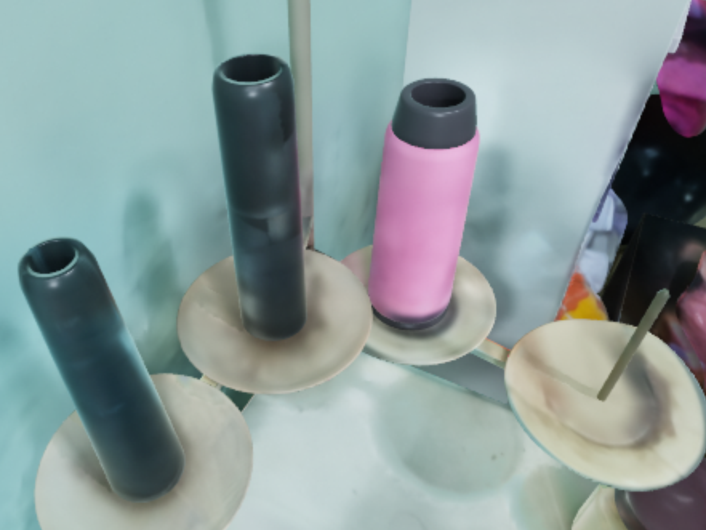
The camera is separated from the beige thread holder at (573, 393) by 16.3 in.
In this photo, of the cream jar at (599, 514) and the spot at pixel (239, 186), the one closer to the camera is the spot at pixel (239, 186).
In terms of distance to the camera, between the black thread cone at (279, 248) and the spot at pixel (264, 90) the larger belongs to the black thread cone at (279, 248).
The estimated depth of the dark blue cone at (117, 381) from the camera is 9.8 in.
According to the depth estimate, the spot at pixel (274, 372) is 13.6 in from the camera.
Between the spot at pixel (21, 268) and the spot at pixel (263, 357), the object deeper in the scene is the spot at pixel (263, 357).
